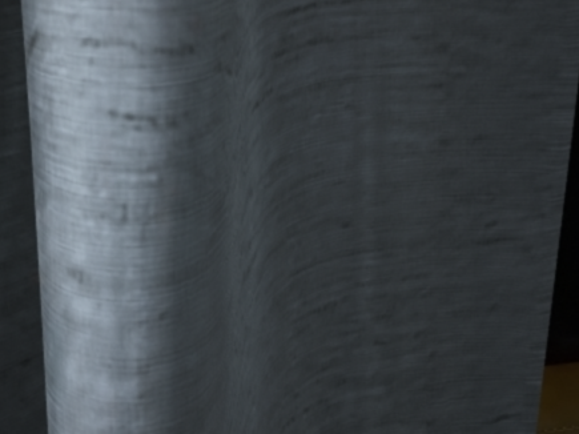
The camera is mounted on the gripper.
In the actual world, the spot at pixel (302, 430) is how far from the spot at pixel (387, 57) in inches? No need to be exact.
5
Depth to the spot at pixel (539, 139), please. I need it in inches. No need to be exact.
13
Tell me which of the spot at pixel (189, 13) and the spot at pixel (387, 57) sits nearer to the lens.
spot at pixel (189, 13)
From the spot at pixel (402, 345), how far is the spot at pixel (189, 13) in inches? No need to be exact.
8
